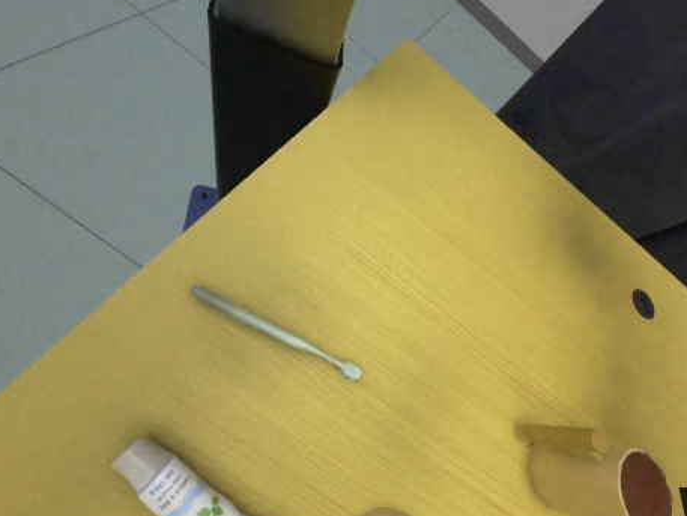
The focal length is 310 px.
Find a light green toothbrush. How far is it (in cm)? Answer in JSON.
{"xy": [211, 298], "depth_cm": 29.0}
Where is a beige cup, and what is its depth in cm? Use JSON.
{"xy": [561, 461], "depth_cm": 34.1}
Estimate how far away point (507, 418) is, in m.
0.386
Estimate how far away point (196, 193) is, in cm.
106.2
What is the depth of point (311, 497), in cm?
28.1
